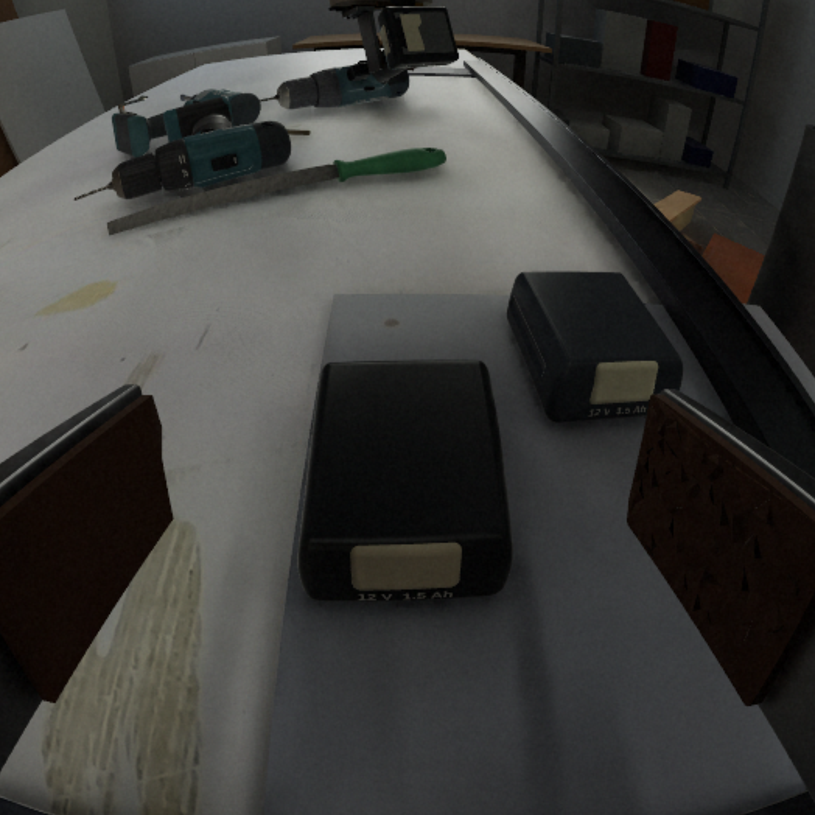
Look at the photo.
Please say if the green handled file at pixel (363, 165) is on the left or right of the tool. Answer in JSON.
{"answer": "left"}
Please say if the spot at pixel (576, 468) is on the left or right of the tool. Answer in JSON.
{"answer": "right"}
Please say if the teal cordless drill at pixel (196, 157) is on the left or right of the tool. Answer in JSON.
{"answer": "left"}
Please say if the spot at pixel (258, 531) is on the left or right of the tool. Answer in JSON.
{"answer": "left"}
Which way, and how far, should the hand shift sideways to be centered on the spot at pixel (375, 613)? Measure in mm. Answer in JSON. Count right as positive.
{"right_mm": -7}
